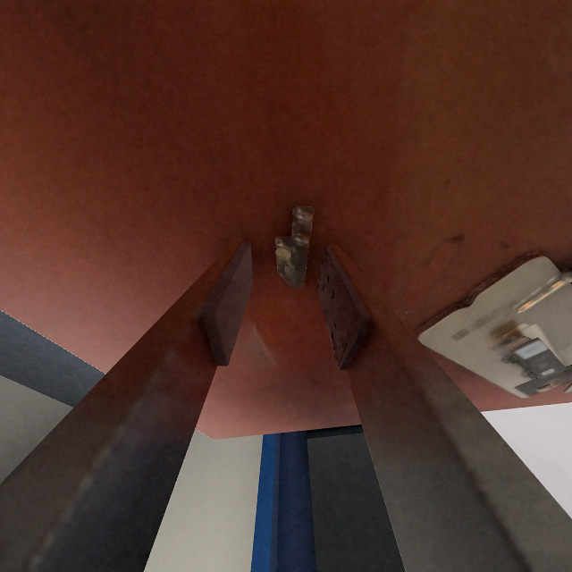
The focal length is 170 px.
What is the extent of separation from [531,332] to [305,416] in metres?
0.202

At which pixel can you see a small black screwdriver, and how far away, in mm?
(567, 275), 86 mm

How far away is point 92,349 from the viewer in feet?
0.423

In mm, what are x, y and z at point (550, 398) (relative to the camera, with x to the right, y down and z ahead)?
(261, 111, 168)

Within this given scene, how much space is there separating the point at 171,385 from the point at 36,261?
0.132 m

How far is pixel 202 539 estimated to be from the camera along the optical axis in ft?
2.939

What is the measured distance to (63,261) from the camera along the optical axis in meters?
0.089

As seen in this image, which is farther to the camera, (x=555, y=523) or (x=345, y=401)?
(x=345, y=401)

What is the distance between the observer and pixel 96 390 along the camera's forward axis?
0.021m

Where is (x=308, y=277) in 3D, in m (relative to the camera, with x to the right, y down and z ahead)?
(0.013, -0.005, 0.094)

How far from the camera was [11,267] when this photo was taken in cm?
9.1

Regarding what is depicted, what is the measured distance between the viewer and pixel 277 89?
0.181ft

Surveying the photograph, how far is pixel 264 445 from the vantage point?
1.124m

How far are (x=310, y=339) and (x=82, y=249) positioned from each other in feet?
0.451

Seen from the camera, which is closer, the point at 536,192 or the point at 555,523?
the point at 555,523

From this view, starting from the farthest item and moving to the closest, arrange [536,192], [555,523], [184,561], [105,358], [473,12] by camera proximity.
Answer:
[184,561] → [105,358] → [536,192] → [473,12] → [555,523]

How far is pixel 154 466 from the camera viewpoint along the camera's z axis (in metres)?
0.024
